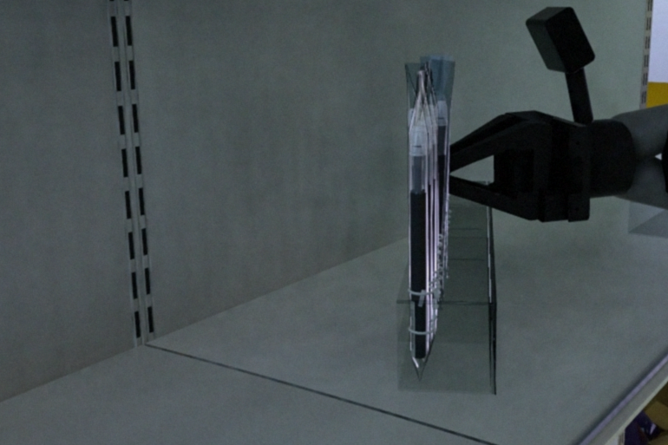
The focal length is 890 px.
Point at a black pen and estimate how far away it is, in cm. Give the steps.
Position in the image: (419, 143)
Edge pixels: (417, 83), (419, 292)
Apparent span = sqrt((419 - 417)**2 + (292 - 83)**2) = 209 px
Physical span ~ 10.7 cm
Depth = focal length * physical span / apparent span = 890 * 10.7 / 209 = 45.6 cm
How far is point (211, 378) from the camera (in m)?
0.48
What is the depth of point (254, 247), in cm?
61.2
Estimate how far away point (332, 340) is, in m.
0.53
